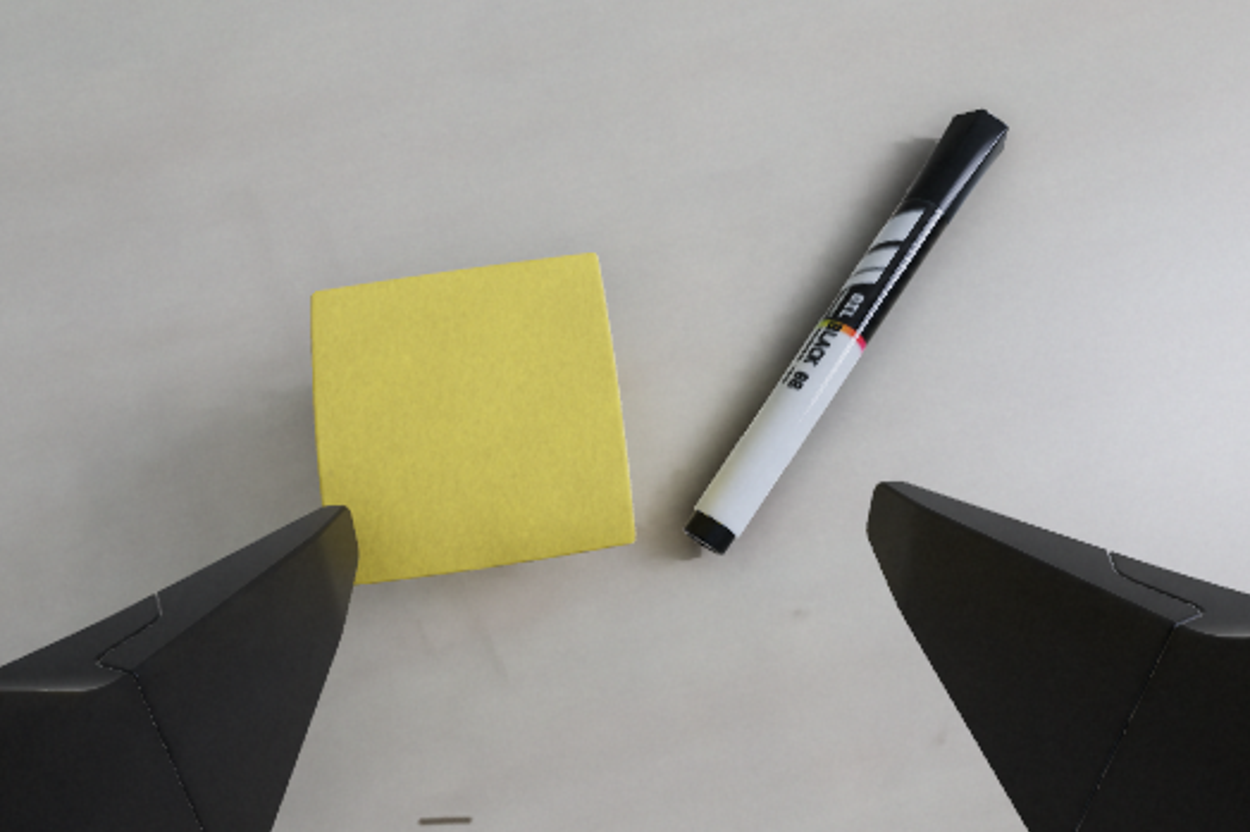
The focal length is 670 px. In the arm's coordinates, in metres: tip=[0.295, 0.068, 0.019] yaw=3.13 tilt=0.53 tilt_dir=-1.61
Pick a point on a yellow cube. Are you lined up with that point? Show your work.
Yellow cube: at (473, 435)
Going straight down, the gripper lands at: (605, 524)
Offset right in the image ≈ -0.025 m
Offset up in the image ≈ 0.020 m
Image right, in the arm's axes = (cos(yaw), sin(yaw)) = (cos(3.13), sin(3.13)) = (-1.000, 0.012)
Image up, in the arm's axes = (-sin(yaw), cos(yaw)) = (-0.012, -1.000)
Move = offset right * image right + offset up * image up = -0.025 * (-1.000, 0.012) + 0.020 * (-0.012, -1.000) = (0.025, -0.020) m
Goal = tip + move = (0.295, 0.068) + (0.025, -0.020) = (0.320, 0.048) m
Length of the move = sqrt(0.025^2 + (-0.020)^2) = 0.032 m
Lined up (within 0.02 m)? 0.032 >= 0.02, so no
